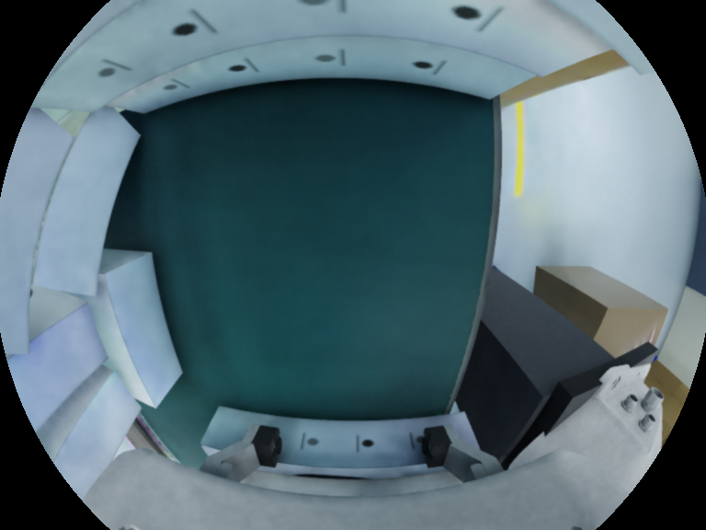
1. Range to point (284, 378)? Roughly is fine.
12 cm
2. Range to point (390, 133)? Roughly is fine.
8 cm
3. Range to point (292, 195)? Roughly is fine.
9 cm
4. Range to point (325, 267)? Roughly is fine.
10 cm
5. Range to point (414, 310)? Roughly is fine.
11 cm
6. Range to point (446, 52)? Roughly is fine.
5 cm
